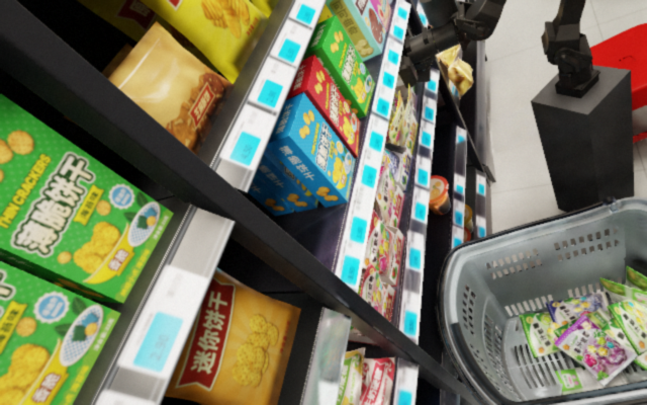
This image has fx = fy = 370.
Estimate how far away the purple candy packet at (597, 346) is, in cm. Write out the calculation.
True size ≈ 9.3 cm
Edges: (582, 365), (607, 335)
Size in the image = sqrt((607 - 582)^2 + (365 - 335)^2) = 39 px
Depth = focal length * true size / size in the image = 370 * 9.3 / 39 = 88.2 cm
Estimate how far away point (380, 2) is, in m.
0.826
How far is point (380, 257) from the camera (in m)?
0.668
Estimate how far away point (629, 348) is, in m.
0.873
